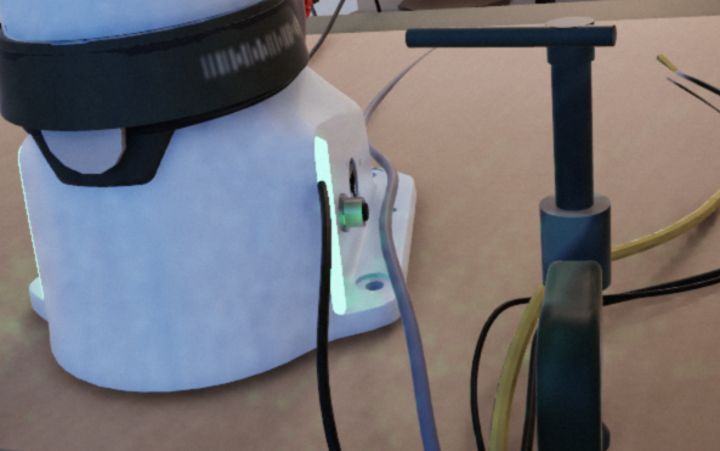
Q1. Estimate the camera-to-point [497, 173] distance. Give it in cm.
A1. 55.9 cm

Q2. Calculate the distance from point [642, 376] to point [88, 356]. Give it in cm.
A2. 22.1 cm

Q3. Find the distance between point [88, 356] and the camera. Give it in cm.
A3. 39.7 cm

